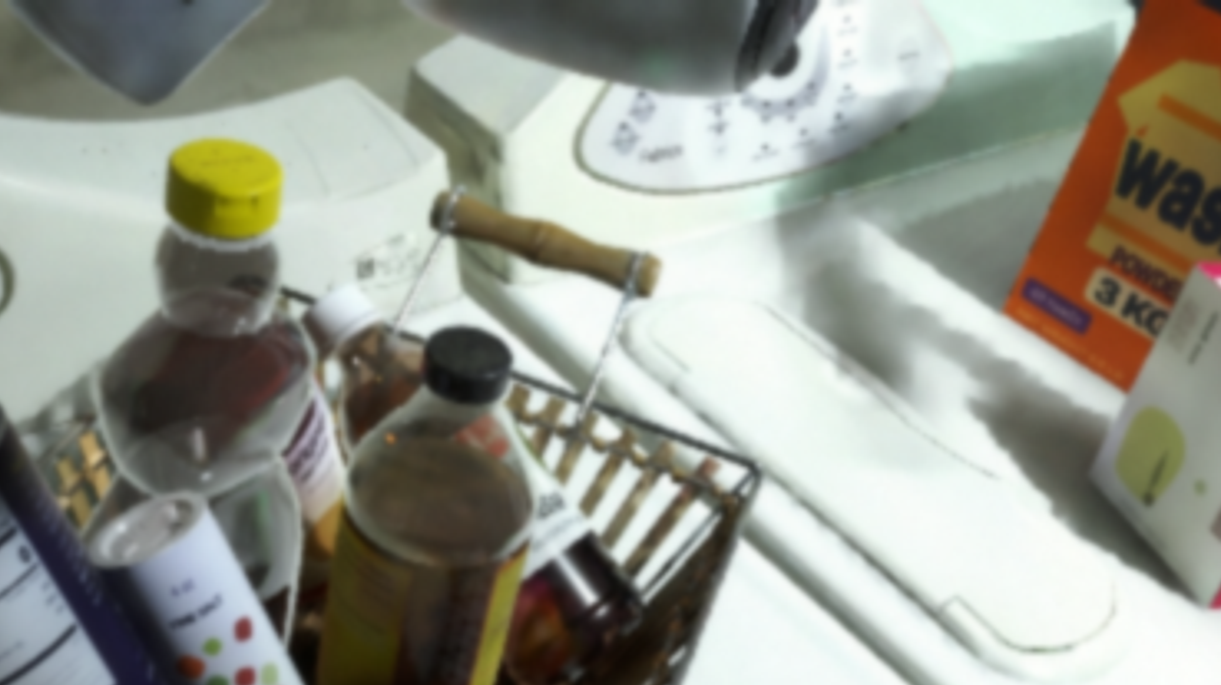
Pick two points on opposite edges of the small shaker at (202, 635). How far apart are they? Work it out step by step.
Actual size ≈ 3.9 cm
Opposite edges: (152, 663), (261, 604)
Apparent size = √((261 − 152)² + (663 − 604)²) = 124 px
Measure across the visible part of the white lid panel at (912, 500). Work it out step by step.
Actual size ≈ 32.8 cm
Opposite edges: (677, 294), (1108, 671)
Apparent size = √((1108 − 677)² + (671 − 294)²) = 573 px
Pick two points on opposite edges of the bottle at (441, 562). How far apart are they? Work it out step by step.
Actual size ≈ 6.8 cm
Opposite edges: (334, 538), (519, 580)
Apparent size = √((519 − 334)² + (580 − 538)²) = 190 px
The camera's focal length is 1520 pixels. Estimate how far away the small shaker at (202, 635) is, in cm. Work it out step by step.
Depth = focal length × actual size ÷ apparent size = 1520 × 3.9 ÷ 124 = 47.8 cm
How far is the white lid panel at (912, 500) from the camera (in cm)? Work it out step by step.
Depth = focal length × actual size ÷ apparent size = 1520 × 32.8 ÷ 573 = 87.0 cm
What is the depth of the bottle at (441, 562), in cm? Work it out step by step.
Depth = focal length × actual size ÷ apparent size = 1520 × 6.8 ÷ 190 = 54.4 cm
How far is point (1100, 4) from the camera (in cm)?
124.3
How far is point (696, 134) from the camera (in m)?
0.959
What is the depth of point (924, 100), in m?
1.096
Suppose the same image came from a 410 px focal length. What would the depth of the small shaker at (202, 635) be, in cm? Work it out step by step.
Depth = focal length × actual size ÷ apparent size = 410 × 3.9 ÷ 124 = 12.9 cm
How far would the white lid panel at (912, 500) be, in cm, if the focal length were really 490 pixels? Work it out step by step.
Depth = focal length × actual size ÷ apparent size = 490 × 32.8 ÷ 573 = 28.0 cm
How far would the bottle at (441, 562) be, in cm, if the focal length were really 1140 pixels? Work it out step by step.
Depth = focal length × actual size ÷ apparent size = 1140 × 6.8 ÷ 190 = 40.8 cm
